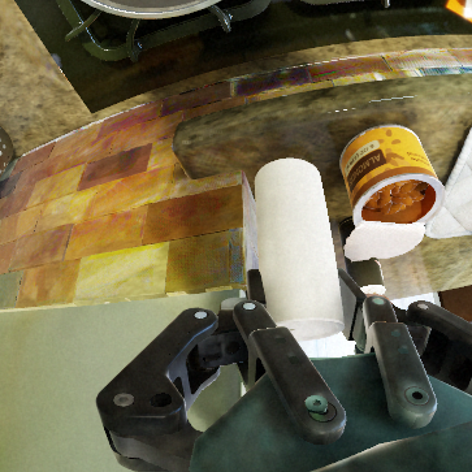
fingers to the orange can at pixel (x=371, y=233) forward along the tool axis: 112 mm
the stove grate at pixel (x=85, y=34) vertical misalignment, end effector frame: Up: 208 mm
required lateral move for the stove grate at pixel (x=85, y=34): Left
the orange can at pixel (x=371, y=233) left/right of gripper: Right
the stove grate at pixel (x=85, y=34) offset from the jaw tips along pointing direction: 205 mm
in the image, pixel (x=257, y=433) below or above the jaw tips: Below
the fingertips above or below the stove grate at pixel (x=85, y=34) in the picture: Below
